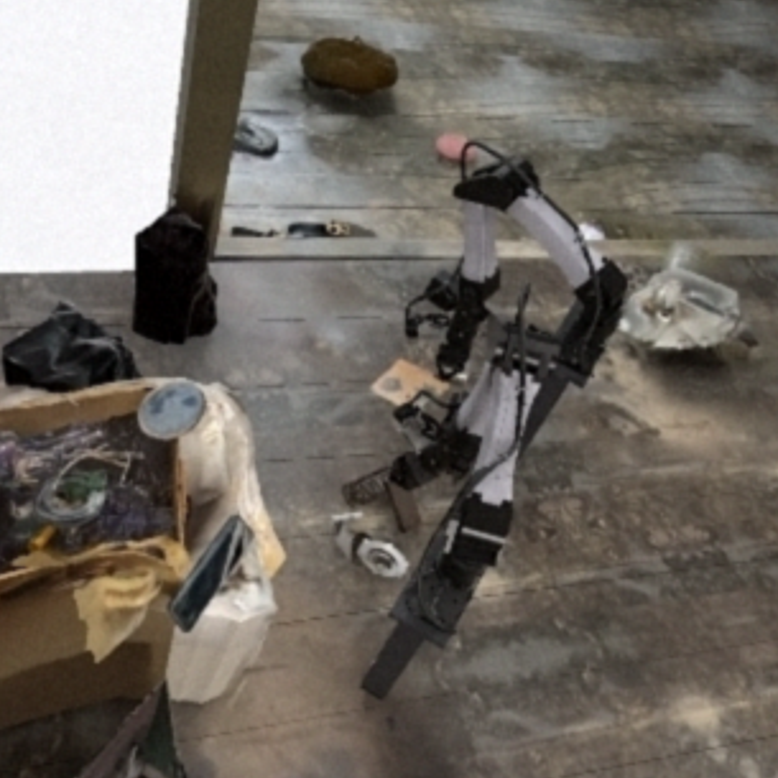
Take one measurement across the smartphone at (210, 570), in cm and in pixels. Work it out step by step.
Actual size: about 18.1 cm
Edge pixels: (176, 622), (244, 521)
Size in the image = sqrt((244 - 176)^2 + (622 - 521)^2) = 122 px
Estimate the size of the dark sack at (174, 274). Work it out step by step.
Actual size: about 33.2 cm
Edge pixels: (174, 193), (174, 344)
Size in the image = 344 - 193 = 151 px
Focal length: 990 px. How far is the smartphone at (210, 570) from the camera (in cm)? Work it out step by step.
Depth = focal length * actual size / size in the image = 990 * 18.1 / 122 = 146.9 cm
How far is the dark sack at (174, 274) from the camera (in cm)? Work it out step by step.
Depth = focal length * actual size / size in the image = 990 * 33.2 / 151 = 217.7 cm
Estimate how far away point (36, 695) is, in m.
1.613
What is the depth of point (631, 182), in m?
3.312
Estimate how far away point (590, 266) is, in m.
1.744
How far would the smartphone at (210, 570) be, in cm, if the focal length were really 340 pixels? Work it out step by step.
Depth = focal length * actual size / size in the image = 340 * 18.1 / 122 = 50.4 cm
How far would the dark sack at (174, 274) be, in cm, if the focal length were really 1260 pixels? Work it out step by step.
Depth = focal length * actual size / size in the image = 1260 * 33.2 / 151 = 277.0 cm
